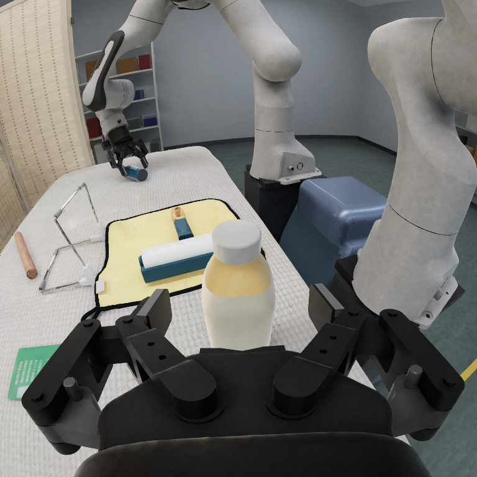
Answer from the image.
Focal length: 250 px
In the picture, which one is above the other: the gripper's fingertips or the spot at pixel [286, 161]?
In the picture, the spot at pixel [286, 161] is above the gripper's fingertips.

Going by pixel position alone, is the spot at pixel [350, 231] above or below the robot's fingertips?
In the picture, the spot at pixel [350, 231] is above the robot's fingertips.

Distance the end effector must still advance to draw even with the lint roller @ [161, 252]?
Estimated 206 millimeters.

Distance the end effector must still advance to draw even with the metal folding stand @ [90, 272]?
Estimated 193 millimeters.

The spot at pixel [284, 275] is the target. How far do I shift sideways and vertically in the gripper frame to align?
It's 76 millimeters right and 67 millimeters down in the gripper's frame.

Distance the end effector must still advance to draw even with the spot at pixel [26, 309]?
Estimated 145 millimeters.

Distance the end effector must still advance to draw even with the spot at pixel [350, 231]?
Estimated 360 millimeters.

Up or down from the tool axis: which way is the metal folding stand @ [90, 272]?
Go down.

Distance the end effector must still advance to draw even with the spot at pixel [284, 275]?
Estimated 226 millimeters.

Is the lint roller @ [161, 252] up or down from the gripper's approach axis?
It's down.

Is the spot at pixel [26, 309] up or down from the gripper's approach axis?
Move the gripper down.

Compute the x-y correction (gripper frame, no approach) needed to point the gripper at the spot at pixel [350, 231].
The sideways and vertical offset from the gripper's axis to the spot at pixel [350, 231] is 255 millimeters right and 19 millimeters down.

